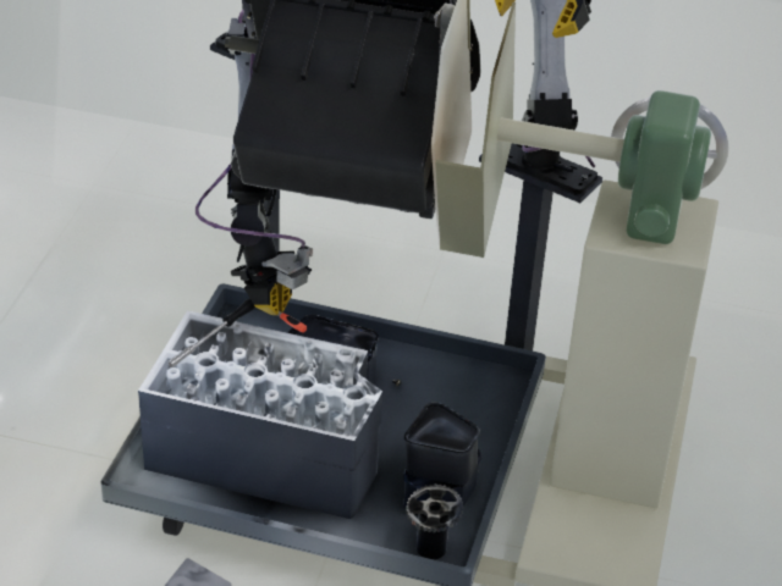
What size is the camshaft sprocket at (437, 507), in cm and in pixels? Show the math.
Physical size ~ 9.5 cm
Opposite edges: (405, 507), (463, 507)
Apparent size = 463 - 405 = 58 px
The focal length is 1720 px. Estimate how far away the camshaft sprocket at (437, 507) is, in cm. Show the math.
Distance from the camera = focal length * physical size / apparent size = 1720 * 9.5 / 58 = 281.7 cm
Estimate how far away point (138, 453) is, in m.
3.059
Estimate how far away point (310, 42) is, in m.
2.669
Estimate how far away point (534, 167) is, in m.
3.043
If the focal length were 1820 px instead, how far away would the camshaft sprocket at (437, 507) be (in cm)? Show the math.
Distance from the camera = focal length * physical size / apparent size = 1820 * 9.5 / 58 = 298.1 cm
